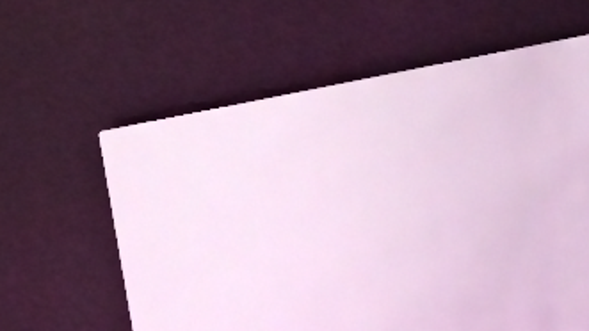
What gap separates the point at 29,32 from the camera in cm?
23.2

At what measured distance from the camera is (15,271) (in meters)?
0.23

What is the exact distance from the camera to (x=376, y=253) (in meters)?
0.21

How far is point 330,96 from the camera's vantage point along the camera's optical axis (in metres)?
0.21

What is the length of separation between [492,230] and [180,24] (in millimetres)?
97

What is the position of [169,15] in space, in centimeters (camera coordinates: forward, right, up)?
(22.8, -3.2, 4.0)

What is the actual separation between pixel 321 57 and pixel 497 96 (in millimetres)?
47

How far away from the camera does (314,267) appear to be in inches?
8.43

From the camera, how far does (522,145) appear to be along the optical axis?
0.686ft

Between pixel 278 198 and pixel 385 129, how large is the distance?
32mm

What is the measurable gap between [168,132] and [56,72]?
0.04m

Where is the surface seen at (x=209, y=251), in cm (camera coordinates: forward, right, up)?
(21.7, -2.1, -2.2)

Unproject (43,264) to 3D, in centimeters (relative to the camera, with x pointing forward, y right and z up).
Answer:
(22.9, -6.4, -2.5)

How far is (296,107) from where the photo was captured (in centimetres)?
21.6

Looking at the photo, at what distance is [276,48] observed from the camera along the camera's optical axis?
22.4 centimetres

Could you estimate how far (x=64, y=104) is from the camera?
0.23m

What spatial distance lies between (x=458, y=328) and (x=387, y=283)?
2.1 cm
